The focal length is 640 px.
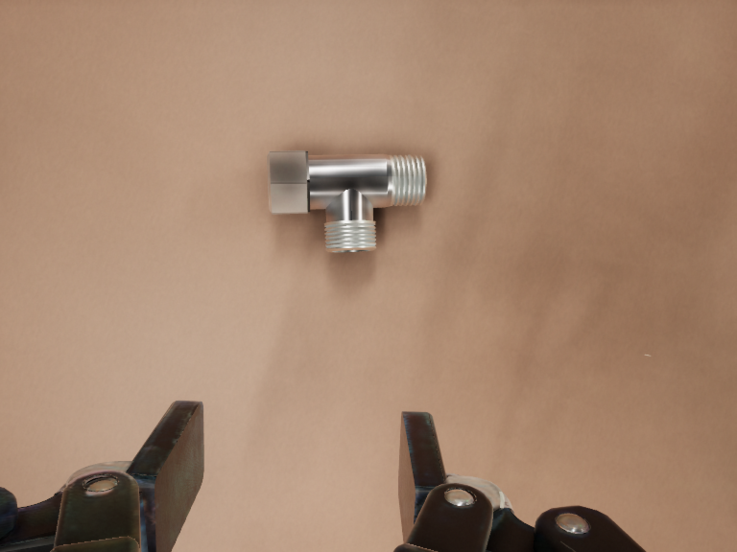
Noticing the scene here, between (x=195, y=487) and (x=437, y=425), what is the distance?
118mm

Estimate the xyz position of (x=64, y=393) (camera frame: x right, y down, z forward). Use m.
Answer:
(-0.115, 0.044, 0.243)

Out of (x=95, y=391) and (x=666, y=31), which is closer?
(x=95, y=391)

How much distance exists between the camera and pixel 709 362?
25.5 cm

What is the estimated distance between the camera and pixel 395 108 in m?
0.258

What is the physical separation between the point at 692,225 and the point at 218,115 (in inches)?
7.69

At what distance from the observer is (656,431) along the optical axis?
25.1 cm

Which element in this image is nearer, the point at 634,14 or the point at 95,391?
the point at 95,391

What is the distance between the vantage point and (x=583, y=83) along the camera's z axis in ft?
0.862

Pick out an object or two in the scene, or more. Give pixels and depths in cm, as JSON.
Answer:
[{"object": "silver metal fitting", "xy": [301, 180], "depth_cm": 22.8}]

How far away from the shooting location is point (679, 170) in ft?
0.857

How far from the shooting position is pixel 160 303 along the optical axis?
24.8 cm

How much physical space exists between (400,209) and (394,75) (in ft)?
0.180

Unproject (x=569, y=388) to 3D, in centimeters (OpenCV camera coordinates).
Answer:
(7.9, 4.4, 25.1)

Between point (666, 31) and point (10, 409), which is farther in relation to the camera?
point (666, 31)

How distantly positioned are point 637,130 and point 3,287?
0.846 ft

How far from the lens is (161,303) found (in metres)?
0.248

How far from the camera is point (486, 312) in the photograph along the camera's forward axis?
0.829 feet
